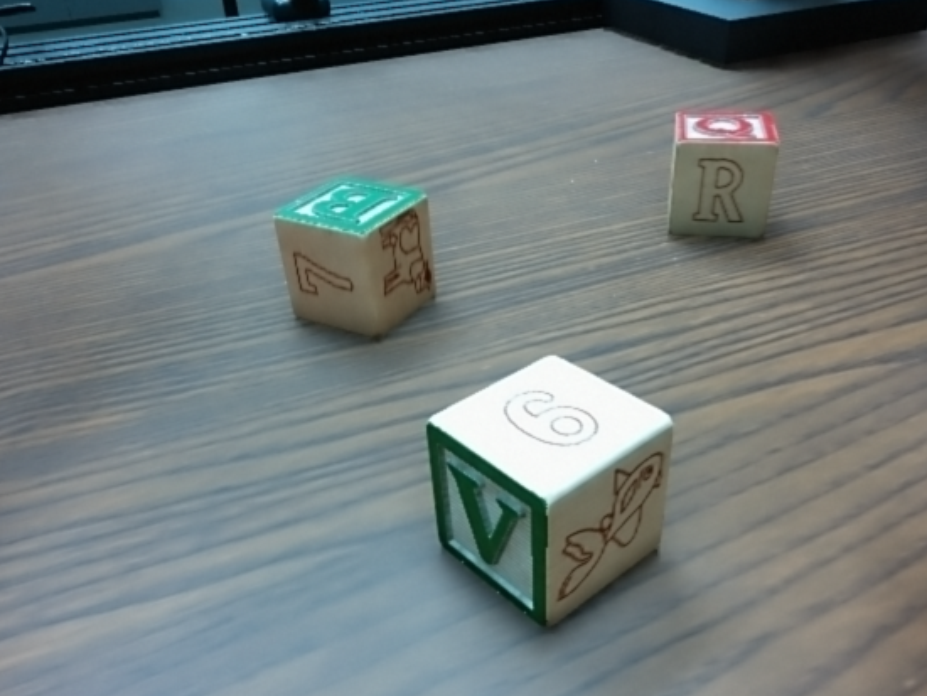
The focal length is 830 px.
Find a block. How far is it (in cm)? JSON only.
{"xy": [380, 265], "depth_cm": 21.1}
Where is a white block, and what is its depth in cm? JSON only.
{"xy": [511, 471], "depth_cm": 12.8}
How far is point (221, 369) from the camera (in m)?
0.212
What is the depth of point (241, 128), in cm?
37.3
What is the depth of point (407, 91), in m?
0.412
